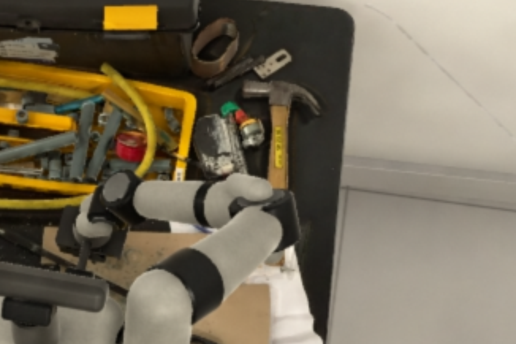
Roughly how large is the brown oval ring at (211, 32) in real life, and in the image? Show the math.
True size ≈ 10.4 cm
Opposite edges: (196, 73), (233, 20)
Apparent size = √((233 − 196)² + (73 − 20)²) = 65 px
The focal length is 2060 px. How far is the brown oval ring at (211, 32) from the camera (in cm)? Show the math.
Depth = focal length × true size ÷ apparent size = 2060 × 10.4 ÷ 65 = 329.6 cm
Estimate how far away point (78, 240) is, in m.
3.059
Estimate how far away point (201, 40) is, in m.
3.316
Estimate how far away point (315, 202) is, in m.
3.235
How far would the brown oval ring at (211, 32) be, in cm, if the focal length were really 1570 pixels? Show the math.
Depth = focal length × true size ÷ apparent size = 1570 × 10.4 ÷ 65 = 251.2 cm
